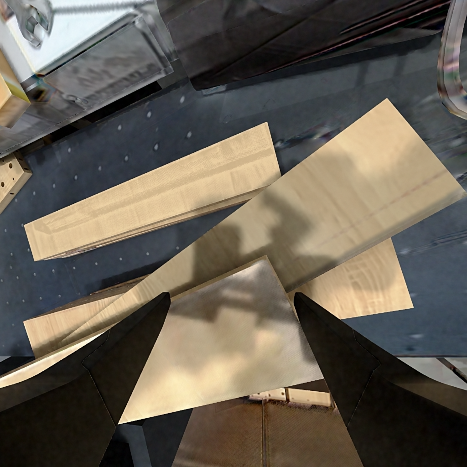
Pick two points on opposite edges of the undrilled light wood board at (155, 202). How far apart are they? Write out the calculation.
Real size ≈ 9.2 cm
Opposite edges: (143, 174), (163, 221)
Apparent size = √((163 − 143)² + (221 − 174)²) = 51 px
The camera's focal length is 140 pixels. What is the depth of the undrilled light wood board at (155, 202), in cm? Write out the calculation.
Depth = focal length × real size / apparent size = 140 × 9.2 / 51 = 25.3 cm
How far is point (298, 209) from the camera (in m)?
0.12
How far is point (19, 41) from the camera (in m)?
0.23
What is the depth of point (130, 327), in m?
0.07
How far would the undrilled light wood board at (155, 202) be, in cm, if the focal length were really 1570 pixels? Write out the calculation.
Depth = focal length × real size / apparent size = 1570 × 9.2 / 51 = 283.2 cm
